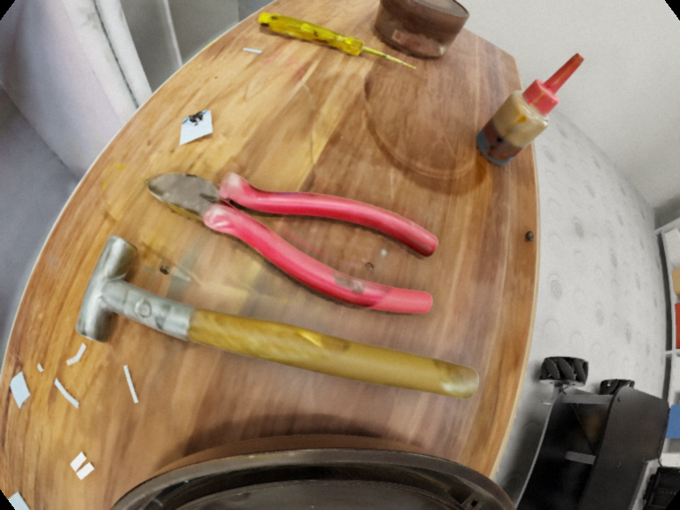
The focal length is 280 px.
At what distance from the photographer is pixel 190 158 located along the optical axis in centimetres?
16.5

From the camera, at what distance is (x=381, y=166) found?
18.8 cm

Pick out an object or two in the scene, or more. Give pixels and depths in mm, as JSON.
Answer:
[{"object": "red handled pliers", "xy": [208, 212], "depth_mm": 139}, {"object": "brown open container", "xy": [420, 43], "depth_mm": 232}, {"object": "yellow handled screwdriver", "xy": [280, 23], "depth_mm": 212}, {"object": "hammer", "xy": [200, 323], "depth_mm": 119}, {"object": "glue bottle", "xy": [500, 150], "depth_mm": 198}]

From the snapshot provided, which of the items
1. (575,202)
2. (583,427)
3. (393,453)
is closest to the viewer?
(393,453)

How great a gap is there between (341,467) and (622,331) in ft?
4.800

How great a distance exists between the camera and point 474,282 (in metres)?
0.173

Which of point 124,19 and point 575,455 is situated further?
point 575,455

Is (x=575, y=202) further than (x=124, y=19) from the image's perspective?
Yes

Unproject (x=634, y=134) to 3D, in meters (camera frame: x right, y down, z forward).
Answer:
(1.880, -0.772, 0.988)

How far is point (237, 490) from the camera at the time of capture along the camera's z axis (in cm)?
7.3

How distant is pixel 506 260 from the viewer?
18.4 cm

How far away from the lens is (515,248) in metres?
0.189

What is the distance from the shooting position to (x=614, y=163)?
1.243m

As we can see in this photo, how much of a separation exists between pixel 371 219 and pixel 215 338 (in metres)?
0.104

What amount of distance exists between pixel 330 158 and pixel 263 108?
6.9cm

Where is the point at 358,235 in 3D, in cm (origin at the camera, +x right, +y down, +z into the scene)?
(1.1, -1.2, 16.8)

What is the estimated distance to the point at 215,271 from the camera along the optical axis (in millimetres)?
146

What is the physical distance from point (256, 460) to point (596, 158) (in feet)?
6.657
